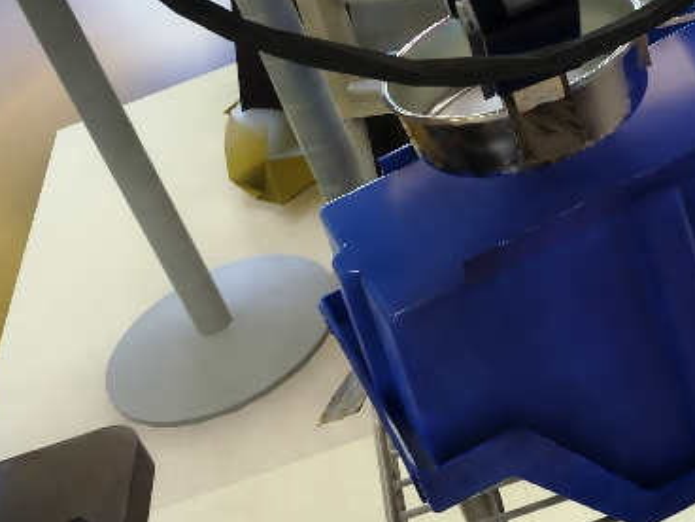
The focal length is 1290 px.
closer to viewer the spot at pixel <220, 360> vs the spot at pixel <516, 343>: the spot at pixel <516, 343>
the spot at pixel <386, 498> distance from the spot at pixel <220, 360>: 56.2 inches
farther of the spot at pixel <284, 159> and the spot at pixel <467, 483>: the spot at pixel <284, 159>
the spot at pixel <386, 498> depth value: 22.0 inches
